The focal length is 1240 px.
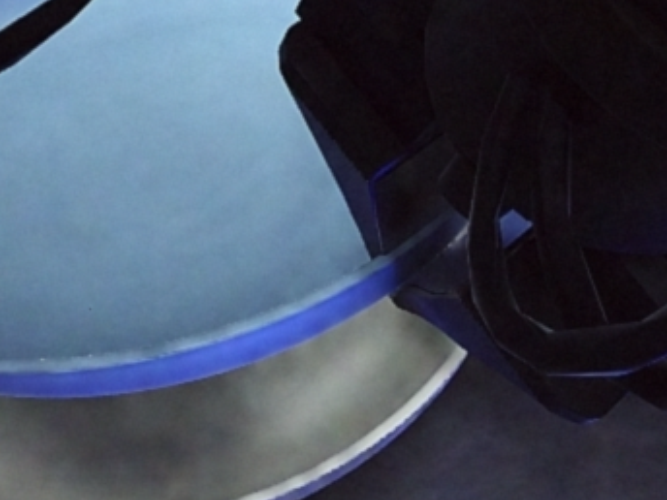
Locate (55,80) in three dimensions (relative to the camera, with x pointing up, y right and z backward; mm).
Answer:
(50, -82, -363)

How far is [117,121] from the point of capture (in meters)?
0.34

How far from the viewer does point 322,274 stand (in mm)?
282

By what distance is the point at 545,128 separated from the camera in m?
0.15

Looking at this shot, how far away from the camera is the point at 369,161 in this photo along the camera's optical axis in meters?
0.19

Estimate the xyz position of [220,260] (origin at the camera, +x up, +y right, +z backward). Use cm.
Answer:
(-0.2, -2.6, -29.1)

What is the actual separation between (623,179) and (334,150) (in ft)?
0.20

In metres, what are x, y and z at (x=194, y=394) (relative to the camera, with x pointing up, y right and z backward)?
(-0.037, -0.036, -0.323)

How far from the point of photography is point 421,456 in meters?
0.31

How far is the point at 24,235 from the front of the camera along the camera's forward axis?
310 mm

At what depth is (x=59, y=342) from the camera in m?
0.28

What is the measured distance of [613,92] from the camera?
13.5 cm

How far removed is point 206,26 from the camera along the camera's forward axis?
373 millimetres
